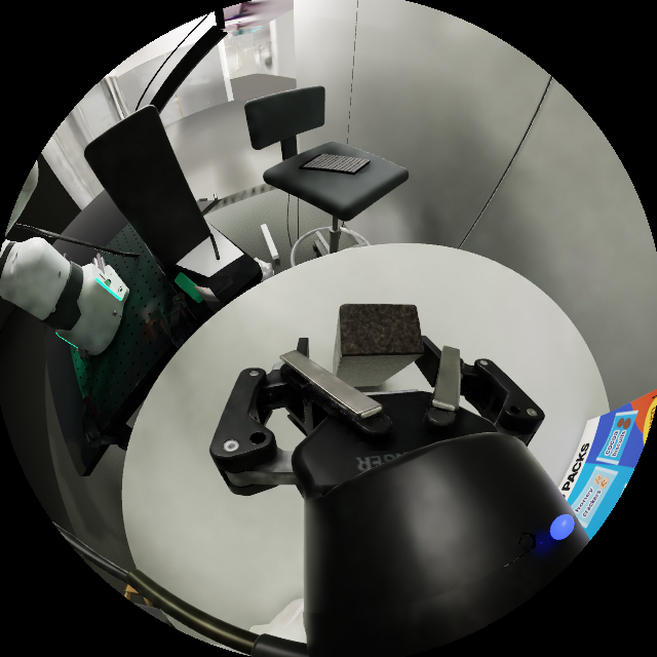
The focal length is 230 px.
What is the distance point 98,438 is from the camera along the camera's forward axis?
0.215m

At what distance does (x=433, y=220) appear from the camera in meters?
0.868

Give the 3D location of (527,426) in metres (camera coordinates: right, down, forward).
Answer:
(0.087, 0.043, 0.069)

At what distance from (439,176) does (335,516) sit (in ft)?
3.353

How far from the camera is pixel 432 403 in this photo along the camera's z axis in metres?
0.078

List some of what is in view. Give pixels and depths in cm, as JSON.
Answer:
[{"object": "dark grey eraser", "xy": [364, 345], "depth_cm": 12.4}, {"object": "stool", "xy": [293, 105], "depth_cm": 59.7}, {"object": "black rectangular slab", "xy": [177, 223], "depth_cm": 31.4}]

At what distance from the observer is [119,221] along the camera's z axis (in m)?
0.456

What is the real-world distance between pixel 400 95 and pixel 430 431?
1170mm

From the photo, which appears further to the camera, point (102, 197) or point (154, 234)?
point (102, 197)

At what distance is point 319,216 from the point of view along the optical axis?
5.947ft

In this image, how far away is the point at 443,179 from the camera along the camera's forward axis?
2.279ft

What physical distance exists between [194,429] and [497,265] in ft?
1.635

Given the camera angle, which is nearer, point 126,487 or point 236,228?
point 126,487

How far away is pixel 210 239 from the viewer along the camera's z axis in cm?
39.3

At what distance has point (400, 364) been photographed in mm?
146

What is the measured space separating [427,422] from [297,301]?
0.736ft

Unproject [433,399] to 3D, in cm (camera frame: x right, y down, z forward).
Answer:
(4.0, 2.7, 7.9)

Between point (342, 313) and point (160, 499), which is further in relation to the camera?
point (160, 499)
